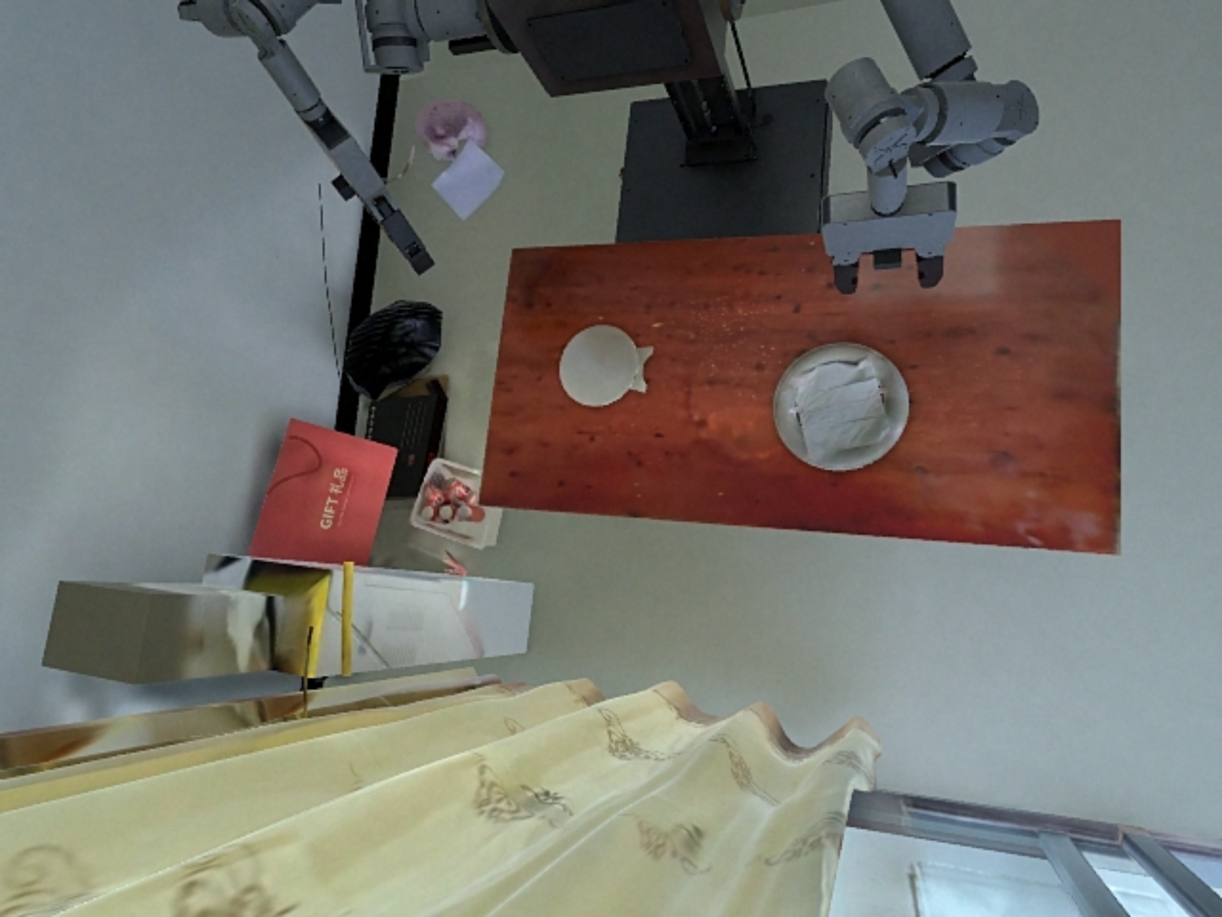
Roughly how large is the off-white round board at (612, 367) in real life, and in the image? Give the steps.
Real size ≈ 18.2 cm
Edge pixels: (561, 359), (643, 373)
Size in the image = √((643 - 561)² + (373 - 359)²) = 83 px
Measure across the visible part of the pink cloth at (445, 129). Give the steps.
Real size ≈ 23.3 cm
Edge pixels: (422, 141), (479, 114)
Size in the image = √((479 - 422)² + (141 - 114)²) = 63 px
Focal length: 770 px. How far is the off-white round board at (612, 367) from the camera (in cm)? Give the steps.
Distance = focal length × real size / size in the image = 770 × 18.2 / 83 = 168.8 cm
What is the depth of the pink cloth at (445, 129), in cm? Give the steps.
Distance = focal length × real size / size in the image = 770 × 23.3 / 63 = 284.8 cm
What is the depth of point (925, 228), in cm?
108.0
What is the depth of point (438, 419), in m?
2.552
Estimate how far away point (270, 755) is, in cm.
105.6
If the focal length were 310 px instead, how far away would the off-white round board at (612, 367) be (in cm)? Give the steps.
Distance = focal length × real size / size in the image = 310 × 18.2 / 83 = 68.0 cm
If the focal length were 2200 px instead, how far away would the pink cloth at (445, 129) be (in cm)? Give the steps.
Distance = focal length × real size / size in the image = 2200 × 23.3 / 63 = 813.7 cm
